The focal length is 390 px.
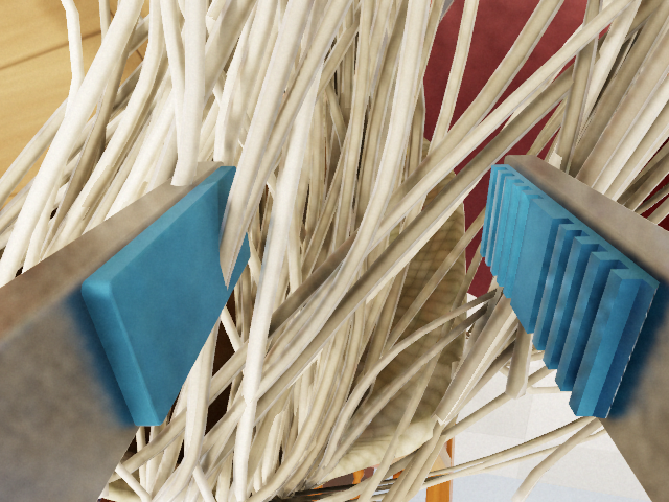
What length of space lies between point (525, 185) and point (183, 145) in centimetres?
5.8

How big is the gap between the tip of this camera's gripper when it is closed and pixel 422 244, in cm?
4.1

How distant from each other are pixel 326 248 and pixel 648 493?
0.09 metres

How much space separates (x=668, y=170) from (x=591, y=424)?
0.210 ft

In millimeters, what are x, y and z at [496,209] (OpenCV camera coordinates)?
(32, -8, 75)

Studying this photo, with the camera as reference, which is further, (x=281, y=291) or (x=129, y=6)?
(x=281, y=291)

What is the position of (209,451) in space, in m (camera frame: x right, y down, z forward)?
(-0.031, 0.050, 0.100)

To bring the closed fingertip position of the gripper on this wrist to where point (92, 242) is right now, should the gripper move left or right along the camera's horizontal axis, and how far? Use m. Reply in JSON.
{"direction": "left", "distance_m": 0.036}

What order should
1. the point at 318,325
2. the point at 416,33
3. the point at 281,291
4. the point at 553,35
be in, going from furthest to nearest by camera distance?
the point at 553,35 > the point at 281,291 > the point at 318,325 > the point at 416,33

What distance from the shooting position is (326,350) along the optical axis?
117 millimetres

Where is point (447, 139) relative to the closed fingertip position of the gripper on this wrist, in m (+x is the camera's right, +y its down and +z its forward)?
(0.019, -0.016, 0.001)

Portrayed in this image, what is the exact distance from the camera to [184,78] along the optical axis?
0.216 ft

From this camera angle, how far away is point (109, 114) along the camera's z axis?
11.9cm

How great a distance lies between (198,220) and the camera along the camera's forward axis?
6.3 centimetres

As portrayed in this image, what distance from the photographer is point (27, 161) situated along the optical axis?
0.451 ft

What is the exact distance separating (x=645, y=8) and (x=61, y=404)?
0.12 meters

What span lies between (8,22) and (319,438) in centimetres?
36.6

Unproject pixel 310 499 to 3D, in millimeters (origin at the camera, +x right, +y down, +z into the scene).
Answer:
(-7, 76, 121)

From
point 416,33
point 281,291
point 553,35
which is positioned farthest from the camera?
point 553,35

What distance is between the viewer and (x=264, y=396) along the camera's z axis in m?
0.10

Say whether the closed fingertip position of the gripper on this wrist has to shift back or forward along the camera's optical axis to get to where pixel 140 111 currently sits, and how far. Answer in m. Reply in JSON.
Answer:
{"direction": "forward", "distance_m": 0.026}

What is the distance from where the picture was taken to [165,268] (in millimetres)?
52

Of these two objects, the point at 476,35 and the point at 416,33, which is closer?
the point at 416,33

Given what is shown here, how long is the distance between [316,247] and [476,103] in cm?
5.8

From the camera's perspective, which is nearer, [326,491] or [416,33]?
[416,33]

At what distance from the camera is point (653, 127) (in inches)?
3.01

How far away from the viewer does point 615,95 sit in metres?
0.09
